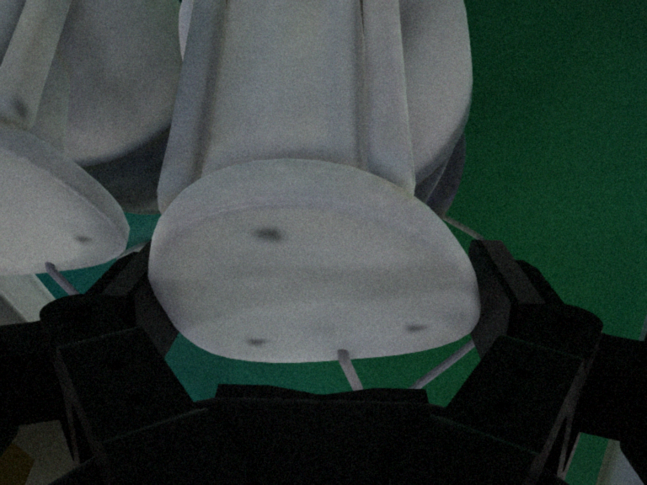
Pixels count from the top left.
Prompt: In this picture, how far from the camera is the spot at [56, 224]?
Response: ~7.3 inches.

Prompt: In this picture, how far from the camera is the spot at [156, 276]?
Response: ~4.7 inches.

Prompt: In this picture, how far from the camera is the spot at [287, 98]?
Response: ~4.7 inches.

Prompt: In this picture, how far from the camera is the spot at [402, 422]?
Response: ~3.2 inches.

